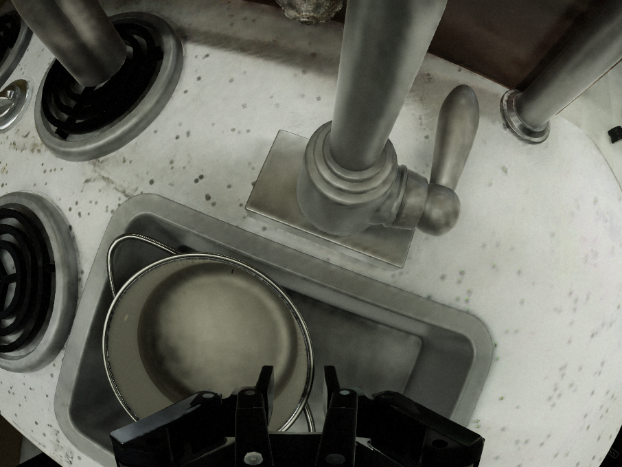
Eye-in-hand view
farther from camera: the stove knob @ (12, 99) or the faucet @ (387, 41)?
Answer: The stove knob.
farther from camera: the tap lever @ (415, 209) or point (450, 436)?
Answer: The tap lever @ (415, 209).
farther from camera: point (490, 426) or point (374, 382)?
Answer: Point (374, 382).
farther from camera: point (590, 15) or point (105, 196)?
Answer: Point (105, 196).
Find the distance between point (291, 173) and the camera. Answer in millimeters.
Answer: 183mm.
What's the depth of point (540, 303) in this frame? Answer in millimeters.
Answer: 189mm.
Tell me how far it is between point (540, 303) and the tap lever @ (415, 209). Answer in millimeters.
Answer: 128mm.
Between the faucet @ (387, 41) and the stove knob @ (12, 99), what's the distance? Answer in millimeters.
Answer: 311mm.
